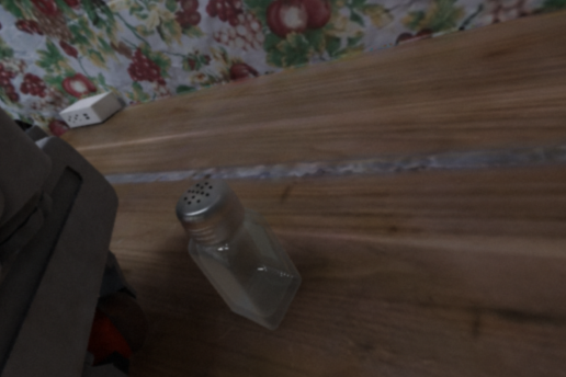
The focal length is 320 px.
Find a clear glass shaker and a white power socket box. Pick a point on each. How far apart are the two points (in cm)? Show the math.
Clear glass shaker: pixel (260, 293), depth ≈ 17.8 cm
White power socket box: pixel (86, 113), depth ≈ 72.4 cm
Offset across the image ≈ 45.9 cm
Depth offset = 72.4 - 17.8 = 54.6 cm
Straight-line distance = sqrt(offset across the image^2 + depth offset^2) = sqrt(45.9^2 + 54.6^2) = 71.3 cm
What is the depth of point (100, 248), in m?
0.201
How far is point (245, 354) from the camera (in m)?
0.191
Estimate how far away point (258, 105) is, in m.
0.471
